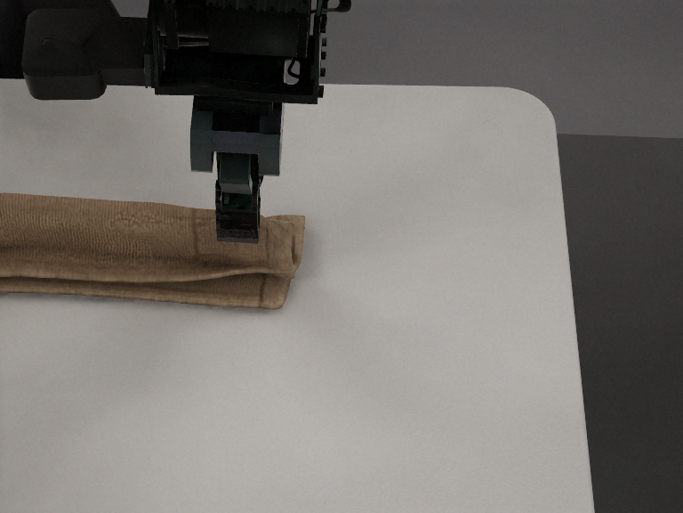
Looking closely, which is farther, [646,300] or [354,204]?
[646,300]

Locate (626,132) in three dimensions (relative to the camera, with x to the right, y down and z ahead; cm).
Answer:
(33.9, -14.8, 290.5)

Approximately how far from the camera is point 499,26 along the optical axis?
302.2 centimetres

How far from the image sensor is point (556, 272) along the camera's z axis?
1690 millimetres

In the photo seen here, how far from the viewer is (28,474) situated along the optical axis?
155.8cm

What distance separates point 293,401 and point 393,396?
0.066 metres

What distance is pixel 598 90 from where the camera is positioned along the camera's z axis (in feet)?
9.684

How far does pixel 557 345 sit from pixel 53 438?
343 mm

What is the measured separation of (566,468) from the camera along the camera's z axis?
157.5 cm

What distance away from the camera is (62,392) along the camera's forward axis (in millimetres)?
1604

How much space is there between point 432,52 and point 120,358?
1.421m

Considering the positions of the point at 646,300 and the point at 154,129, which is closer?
the point at 154,129

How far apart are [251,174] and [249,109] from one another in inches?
3.50

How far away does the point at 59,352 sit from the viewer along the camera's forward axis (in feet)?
5.339

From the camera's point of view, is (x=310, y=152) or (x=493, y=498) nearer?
(x=493, y=498)

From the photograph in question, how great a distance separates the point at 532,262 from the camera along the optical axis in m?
1.696

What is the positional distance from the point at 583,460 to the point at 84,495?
0.322 meters

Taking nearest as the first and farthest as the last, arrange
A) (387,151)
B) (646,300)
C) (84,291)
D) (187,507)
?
(187,507) → (84,291) → (387,151) → (646,300)

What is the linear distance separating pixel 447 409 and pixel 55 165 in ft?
1.148

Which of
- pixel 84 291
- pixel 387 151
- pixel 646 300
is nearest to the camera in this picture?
pixel 84 291

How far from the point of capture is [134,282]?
1.664 m

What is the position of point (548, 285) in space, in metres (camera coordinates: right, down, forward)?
(0.142, 0.020, 1.682)

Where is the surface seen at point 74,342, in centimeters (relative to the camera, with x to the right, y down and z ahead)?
(-17.9, 5.7, 163.4)
